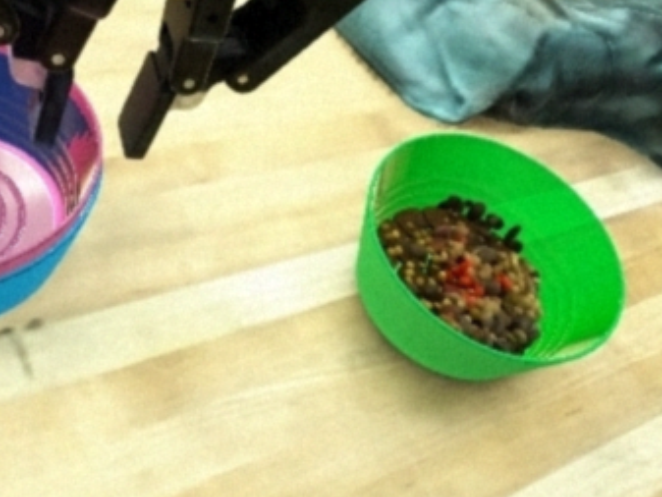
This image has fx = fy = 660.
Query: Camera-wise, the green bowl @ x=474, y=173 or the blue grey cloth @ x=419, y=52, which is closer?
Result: green bowl
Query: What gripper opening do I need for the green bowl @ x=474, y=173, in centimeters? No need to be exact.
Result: 12
